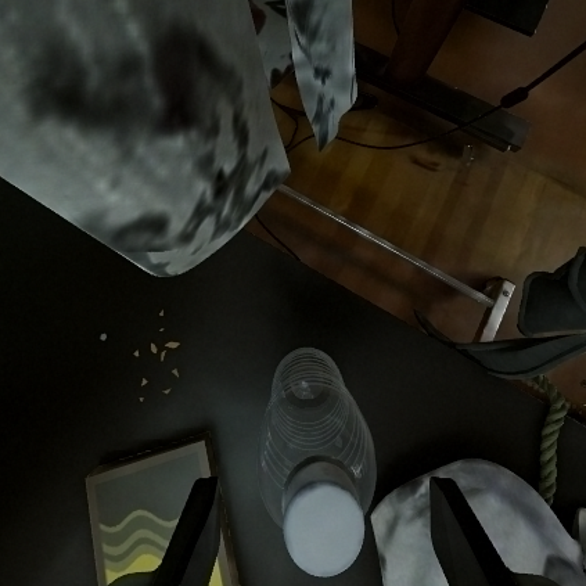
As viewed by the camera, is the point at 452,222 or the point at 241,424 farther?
the point at 452,222

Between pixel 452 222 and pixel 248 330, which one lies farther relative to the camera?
pixel 452 222

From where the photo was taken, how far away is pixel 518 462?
33.8 cm

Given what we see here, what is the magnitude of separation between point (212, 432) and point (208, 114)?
1.053ft

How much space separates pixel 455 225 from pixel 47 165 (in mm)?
868

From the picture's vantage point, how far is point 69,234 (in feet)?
1.09

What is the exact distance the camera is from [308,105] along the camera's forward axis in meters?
0.11

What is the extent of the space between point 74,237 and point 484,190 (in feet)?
2.83

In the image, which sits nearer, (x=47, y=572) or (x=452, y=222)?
(x=47, y=572)

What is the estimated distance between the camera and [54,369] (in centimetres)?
34.0

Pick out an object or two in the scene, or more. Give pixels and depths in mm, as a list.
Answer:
- water bottle [299, 407]: 180 mm
- twisted cord [546, 478]: 329 mm

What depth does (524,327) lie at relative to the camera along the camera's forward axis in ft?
1.25

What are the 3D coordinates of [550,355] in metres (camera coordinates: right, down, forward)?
(0.181, 0.034, 0.238)

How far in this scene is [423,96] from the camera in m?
0.64

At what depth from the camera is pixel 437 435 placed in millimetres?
338

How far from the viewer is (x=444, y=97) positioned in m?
0.64

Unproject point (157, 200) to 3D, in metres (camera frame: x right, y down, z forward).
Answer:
(-0.030, -0.023, 0.071)
